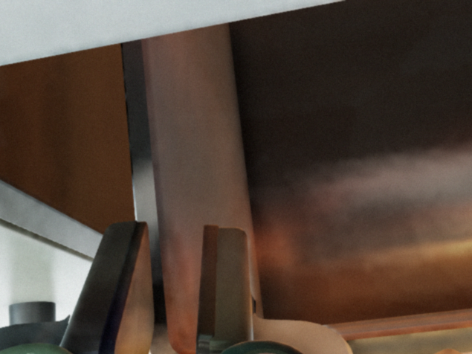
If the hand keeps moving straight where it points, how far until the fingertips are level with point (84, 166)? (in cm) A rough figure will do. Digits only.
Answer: 2
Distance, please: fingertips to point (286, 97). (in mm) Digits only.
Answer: 150
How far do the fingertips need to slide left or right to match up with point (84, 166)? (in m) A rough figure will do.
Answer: left by 0.02
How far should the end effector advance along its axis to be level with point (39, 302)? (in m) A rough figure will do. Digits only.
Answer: 0.09
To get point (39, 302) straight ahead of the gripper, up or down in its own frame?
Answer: down
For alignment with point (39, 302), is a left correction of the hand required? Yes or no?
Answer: yes
